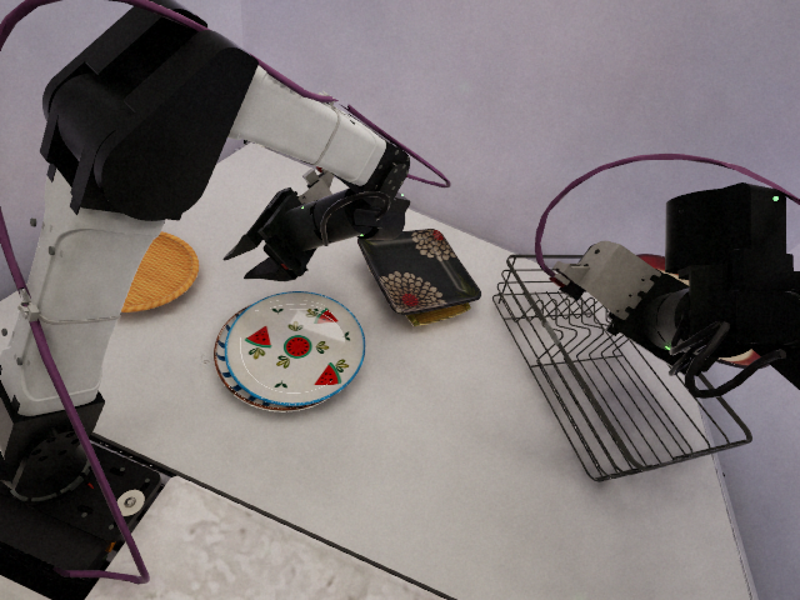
What's the actual width of the white plate at 300,336? Reply in plain English.
Answer: I'd say 0.203 m.
I want to know how far the white plate at 300,336 is from the camera. Reply in plain English.
Answer: Estimated at 0.611 m.
